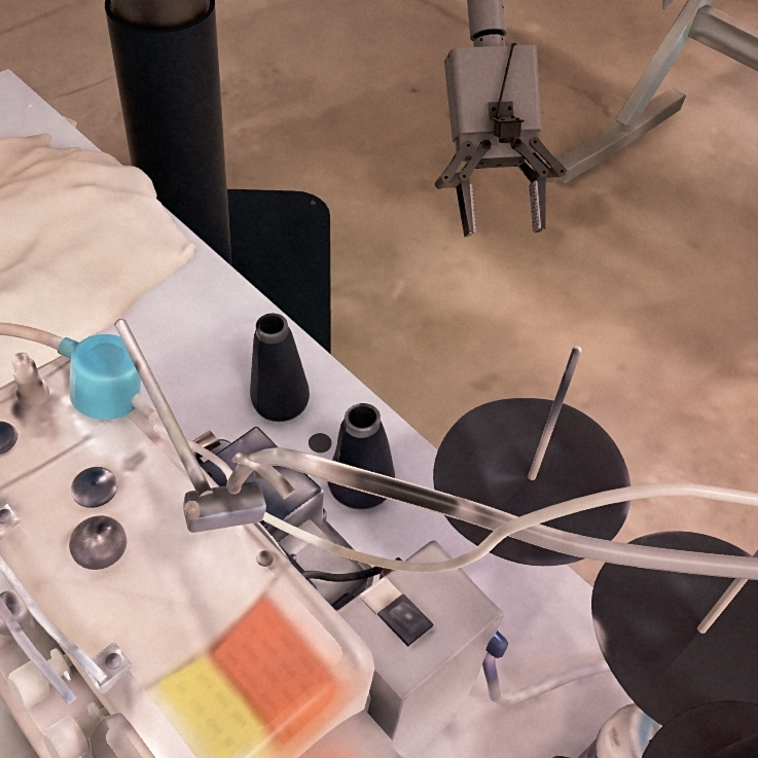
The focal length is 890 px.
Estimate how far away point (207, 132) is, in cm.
136.6
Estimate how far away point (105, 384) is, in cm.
51.2
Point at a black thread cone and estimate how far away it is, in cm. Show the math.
Pixel: (273, 386)
Endpoints: (250, 367), (303, 367)
Size in the image = 303 - 250 = 53 px
Physical size ≈ 4.8 cm
Depth = focal length * physical size / size in the image = 890 * 4.8 / 53 = 80.6 cm
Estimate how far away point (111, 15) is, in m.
1.228
